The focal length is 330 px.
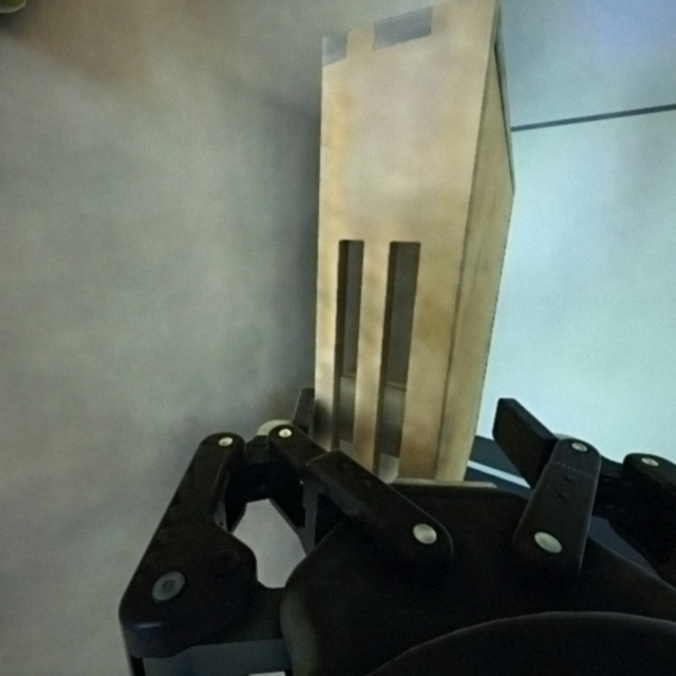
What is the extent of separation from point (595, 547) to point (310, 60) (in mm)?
190

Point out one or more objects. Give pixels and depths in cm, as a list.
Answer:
- wooden crate (438, 151): 10.1 cm

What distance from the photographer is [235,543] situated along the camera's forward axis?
7.1 cm

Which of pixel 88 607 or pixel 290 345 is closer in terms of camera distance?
pixel 88 607

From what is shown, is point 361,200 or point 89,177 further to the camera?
point 361,200

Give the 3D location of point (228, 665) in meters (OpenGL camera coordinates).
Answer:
(-0.021, -0.062, -0.063)

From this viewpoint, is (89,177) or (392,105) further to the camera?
(392,105)

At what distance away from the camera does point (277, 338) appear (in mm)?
153

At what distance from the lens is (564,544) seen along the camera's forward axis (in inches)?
2.76

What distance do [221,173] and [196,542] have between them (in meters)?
0.109

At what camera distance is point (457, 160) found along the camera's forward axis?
0.326ft

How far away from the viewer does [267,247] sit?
138mm

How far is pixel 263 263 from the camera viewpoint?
138 millimetres

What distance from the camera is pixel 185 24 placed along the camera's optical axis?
9.6cm

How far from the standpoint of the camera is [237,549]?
70 mm

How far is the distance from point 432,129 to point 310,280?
0.085 metres

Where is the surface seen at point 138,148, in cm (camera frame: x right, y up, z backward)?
(-5.4, 5.2, -9.1)
